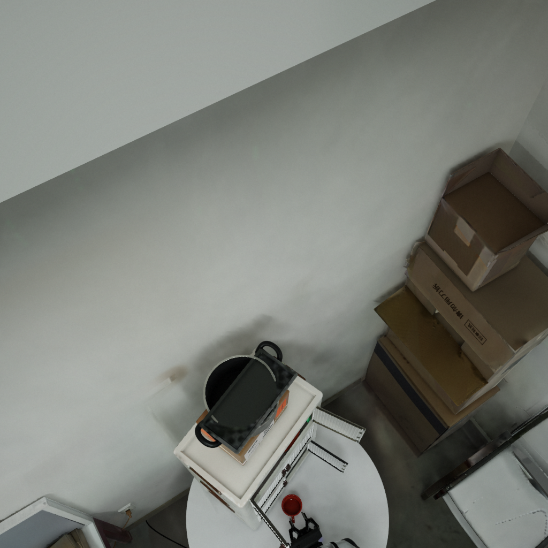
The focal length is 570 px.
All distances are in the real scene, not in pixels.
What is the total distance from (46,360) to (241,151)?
0.720 m

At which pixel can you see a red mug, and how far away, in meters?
(291, 501), 2.596 meters

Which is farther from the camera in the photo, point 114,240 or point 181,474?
point 181,474

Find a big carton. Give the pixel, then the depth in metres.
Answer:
[413,394], 2.896 metres

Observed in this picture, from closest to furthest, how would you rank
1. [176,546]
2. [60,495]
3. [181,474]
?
[60,495] → [181,474] → [176,546]

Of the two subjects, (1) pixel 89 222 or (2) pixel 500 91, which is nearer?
(1) pixel 89 222

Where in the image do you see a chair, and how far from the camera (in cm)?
[500, 513], 273.1 cm

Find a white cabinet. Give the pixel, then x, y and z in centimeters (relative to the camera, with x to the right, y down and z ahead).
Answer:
(296, 457), at (9.5, 76.6, 237.8)

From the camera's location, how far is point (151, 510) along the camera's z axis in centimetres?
318.7

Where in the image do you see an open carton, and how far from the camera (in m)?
[484,349], 2.100 m

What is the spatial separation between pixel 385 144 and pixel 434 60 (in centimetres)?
25.3

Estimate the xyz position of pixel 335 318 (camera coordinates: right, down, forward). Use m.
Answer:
(0.258, 0.186, 2.403)

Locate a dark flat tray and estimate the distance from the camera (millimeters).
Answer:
[240, 414], 1704 millimeters

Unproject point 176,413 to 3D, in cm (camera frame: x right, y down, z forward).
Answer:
(-38.0, 54.3, 222.2)

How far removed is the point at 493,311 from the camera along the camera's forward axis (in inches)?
80.74

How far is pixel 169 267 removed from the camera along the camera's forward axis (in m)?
1.413

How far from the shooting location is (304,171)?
141.6 cm

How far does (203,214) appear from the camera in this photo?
52.04 inches

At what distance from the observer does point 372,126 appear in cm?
142.9

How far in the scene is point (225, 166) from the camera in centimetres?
123.0

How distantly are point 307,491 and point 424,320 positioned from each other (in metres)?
0.959

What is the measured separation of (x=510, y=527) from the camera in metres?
2.693

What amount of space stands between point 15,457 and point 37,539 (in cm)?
79.2
